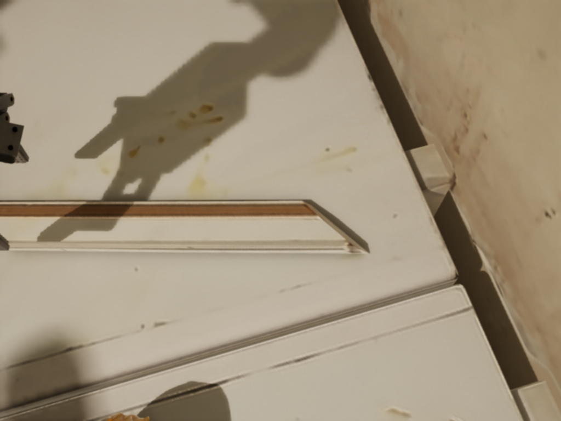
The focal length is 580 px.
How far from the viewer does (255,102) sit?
2.157ft

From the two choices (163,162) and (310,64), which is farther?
(310,64)

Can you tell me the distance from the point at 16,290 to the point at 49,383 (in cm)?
9.9

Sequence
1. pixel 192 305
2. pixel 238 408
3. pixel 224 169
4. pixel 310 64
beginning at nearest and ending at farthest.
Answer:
pixel 238 408
pixel 192 305
pixel 224 169
pixel 310 64

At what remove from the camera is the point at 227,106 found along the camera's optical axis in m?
0.66

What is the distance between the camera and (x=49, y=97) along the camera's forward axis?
663 mm

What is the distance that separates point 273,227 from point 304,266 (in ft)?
0.16

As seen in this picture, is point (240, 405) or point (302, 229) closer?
point (240, 405)

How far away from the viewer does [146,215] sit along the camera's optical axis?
0.58m

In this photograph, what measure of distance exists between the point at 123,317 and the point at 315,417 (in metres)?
0.20

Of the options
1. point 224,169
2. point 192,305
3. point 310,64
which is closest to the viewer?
point 192,305

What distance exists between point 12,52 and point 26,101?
0.251ft

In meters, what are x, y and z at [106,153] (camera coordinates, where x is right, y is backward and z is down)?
(-0.189, -0.630, -0.061)

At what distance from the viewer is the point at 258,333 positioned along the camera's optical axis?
547mm

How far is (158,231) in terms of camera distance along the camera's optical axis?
0.57 m

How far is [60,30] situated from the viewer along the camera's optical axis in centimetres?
70.4

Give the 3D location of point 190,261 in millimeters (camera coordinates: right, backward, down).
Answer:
(-89, -577, 51)

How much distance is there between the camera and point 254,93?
2.175 feet

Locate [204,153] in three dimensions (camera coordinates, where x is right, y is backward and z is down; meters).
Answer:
(-0.083, -0.630, -0.062)

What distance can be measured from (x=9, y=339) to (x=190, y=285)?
174 mm

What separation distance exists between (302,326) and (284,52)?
1.062ft

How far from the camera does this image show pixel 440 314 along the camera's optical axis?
55.2cm

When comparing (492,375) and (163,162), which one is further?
(163,162)
